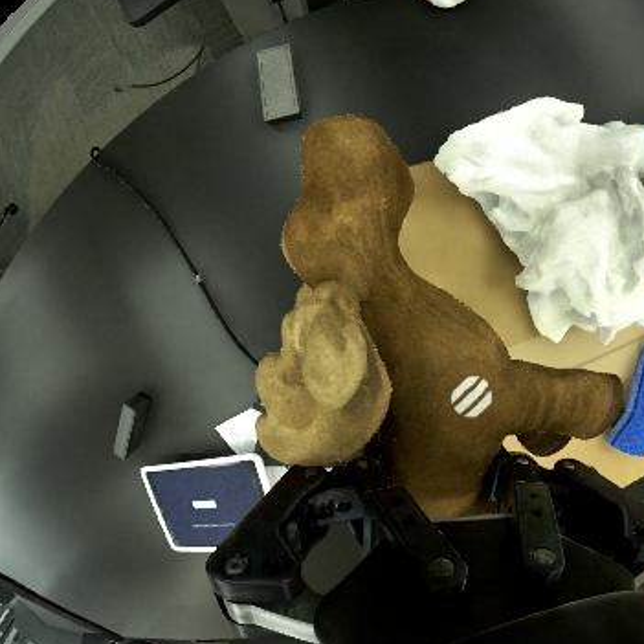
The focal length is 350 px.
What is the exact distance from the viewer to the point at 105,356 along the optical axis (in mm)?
572

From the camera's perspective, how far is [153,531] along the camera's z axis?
672 mm

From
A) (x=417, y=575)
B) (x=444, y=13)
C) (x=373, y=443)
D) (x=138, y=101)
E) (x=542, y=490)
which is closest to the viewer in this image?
(x=417, y=575)

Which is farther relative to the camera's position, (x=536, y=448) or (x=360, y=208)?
(x=536, y=448)

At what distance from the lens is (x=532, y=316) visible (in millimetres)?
213

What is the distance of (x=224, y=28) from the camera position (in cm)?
103.3

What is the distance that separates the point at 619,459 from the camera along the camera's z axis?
0.232m

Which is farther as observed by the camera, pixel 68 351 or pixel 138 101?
pixel 138 101

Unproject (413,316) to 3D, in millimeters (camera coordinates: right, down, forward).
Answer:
(30, -2, 111)

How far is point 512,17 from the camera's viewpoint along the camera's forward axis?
361 mm

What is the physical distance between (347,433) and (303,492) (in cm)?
2.3

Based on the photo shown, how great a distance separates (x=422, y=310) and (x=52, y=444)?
94.2cm

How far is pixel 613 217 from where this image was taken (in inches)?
6.07

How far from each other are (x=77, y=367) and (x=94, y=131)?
4.049 ft

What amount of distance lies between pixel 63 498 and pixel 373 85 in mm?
1166

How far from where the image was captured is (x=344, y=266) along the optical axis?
10.7cm

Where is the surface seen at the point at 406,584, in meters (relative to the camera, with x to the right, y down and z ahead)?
(0.018, 0.059, 0.061)

